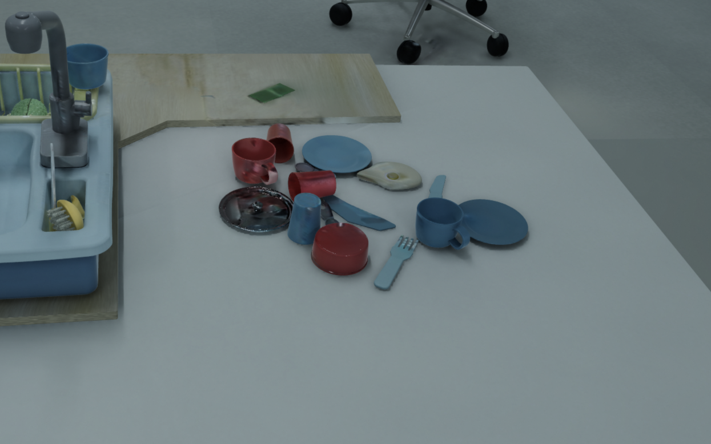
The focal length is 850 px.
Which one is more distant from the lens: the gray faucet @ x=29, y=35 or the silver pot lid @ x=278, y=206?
Farther: the silver pot lid
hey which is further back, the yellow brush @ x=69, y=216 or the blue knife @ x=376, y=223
The blue knife.
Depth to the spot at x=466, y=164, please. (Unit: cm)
It's about 124.7 cm away.
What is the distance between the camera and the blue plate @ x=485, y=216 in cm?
That's 113.8 cm.
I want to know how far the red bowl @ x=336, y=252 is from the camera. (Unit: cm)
99.5 cm from the camera.
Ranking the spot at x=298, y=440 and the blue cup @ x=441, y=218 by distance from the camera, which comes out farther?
My answer is the blue cup @ x=441, y=218.
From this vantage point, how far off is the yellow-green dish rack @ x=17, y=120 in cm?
100.8 cm, roughly.
